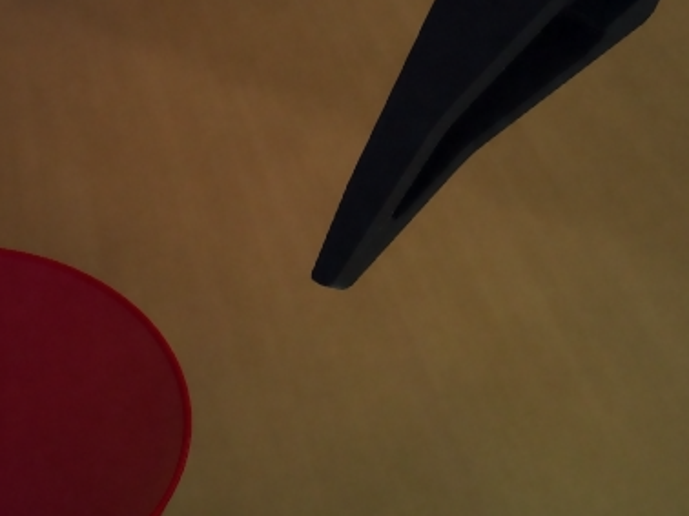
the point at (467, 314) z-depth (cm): 38.5
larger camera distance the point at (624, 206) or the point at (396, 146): point at (624, 206)
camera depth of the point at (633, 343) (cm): 39.1
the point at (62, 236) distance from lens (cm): 37.3
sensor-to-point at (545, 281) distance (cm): 40.3
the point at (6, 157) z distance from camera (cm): 39.2
